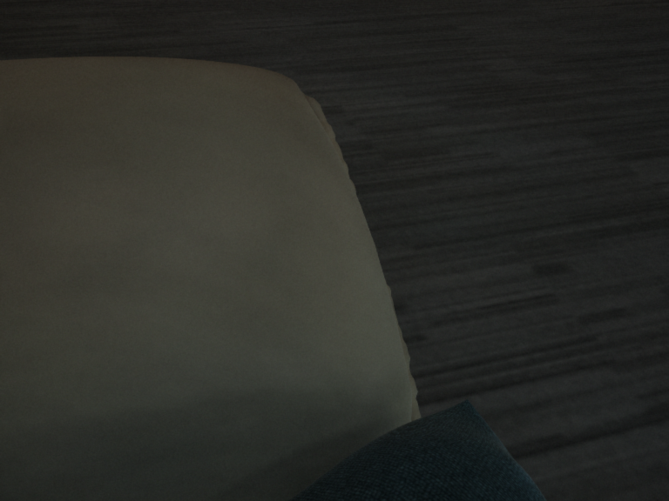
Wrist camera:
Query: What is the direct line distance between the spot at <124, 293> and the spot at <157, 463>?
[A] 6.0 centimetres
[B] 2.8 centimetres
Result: [A]
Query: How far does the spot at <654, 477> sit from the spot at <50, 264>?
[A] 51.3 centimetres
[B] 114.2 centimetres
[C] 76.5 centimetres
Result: [C]
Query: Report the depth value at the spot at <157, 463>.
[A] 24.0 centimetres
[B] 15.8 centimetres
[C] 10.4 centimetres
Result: [A]
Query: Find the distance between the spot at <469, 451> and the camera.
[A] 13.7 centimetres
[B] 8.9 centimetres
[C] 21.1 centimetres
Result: [C]
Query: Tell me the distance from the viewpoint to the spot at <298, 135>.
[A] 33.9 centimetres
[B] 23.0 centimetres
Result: [A]
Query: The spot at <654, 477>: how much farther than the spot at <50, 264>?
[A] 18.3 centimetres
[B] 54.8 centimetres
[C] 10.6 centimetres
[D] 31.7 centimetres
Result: [B]
